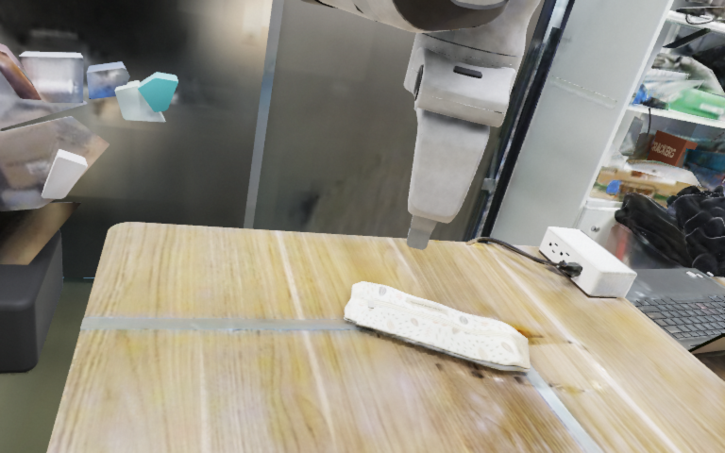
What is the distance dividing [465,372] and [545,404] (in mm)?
85

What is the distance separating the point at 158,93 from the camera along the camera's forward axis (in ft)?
4.425

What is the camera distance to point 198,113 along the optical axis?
178.5cm

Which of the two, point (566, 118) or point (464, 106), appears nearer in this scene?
point (464, 106)

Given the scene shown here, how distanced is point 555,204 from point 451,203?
5.745 feet

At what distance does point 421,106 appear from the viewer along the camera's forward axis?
0.377 meters

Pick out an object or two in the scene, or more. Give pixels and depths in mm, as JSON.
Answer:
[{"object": "white pouch", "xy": [451, 337], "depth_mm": 599}, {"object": "white power socket box", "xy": [596, 260], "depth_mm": 794}]

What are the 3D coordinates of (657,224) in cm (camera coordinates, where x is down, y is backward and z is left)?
(-0.8, -172.5, -95.4)

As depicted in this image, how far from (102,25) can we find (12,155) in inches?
19.13

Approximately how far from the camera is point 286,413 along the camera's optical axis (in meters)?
0.468

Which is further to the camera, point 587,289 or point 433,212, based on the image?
point 587,289

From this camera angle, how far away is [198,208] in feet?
6.376

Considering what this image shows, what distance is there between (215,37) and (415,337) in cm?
141.6

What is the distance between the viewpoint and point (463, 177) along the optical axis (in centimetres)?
38.1

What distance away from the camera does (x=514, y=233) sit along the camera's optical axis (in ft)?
7.323

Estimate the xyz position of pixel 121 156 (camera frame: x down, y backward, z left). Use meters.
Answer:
(-0.234, -1.778, 0.804)

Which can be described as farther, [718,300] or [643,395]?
[718,300]

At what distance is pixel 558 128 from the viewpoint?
6.634 ft
